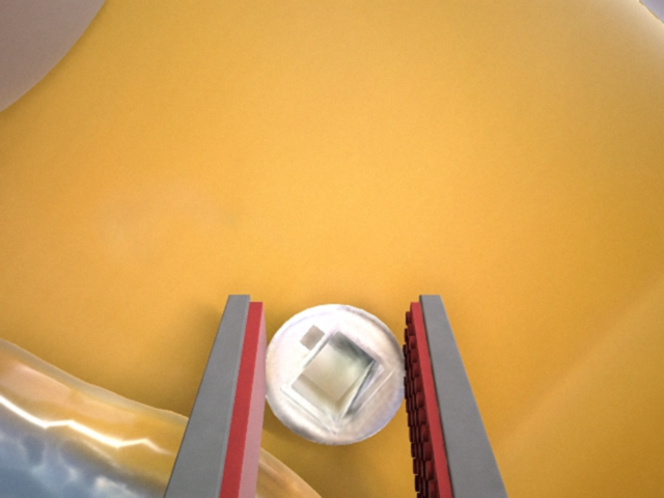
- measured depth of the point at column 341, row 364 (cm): 16
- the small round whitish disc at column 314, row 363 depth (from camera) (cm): 16
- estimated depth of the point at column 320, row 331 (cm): 15
